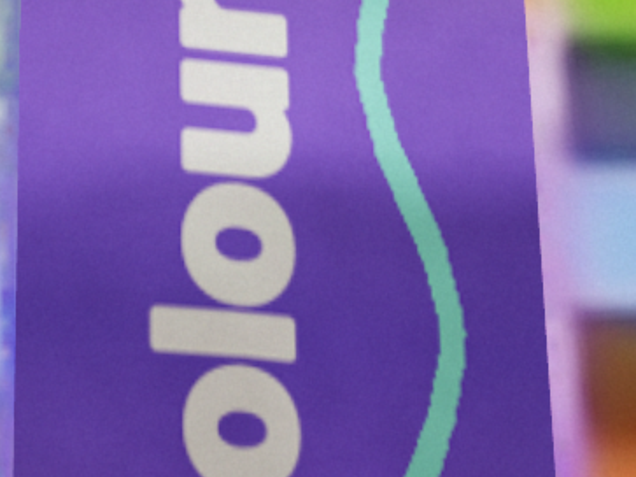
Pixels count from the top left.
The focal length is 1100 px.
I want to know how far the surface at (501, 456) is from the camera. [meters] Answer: 0.077 meters
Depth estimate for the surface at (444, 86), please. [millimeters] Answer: 83 millimeters
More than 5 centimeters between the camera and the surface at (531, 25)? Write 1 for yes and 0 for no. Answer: 1
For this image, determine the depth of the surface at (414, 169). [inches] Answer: 3.2 inches
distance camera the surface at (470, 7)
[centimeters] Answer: 8.4 centimeters
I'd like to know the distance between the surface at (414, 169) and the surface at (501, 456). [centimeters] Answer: 2.1 centimeters
